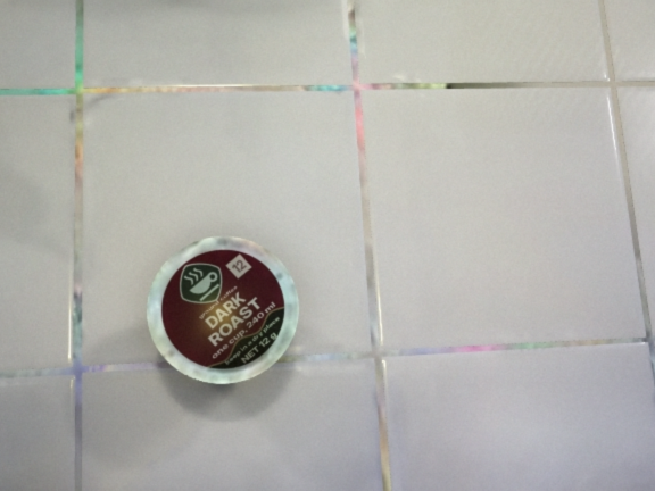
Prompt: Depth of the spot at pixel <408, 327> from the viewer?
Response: The spot at pixel <408, 327> has a depth from the camera of 14.7 in.

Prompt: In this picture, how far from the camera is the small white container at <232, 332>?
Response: Along the camera's viewing axis, the small white container at <232, 332> is 12.6 in out.

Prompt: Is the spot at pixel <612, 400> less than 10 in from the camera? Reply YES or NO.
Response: NO

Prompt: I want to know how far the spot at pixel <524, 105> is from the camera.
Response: The spot at pixel <524, 105> lies at roughly 15.9 in from the camera.

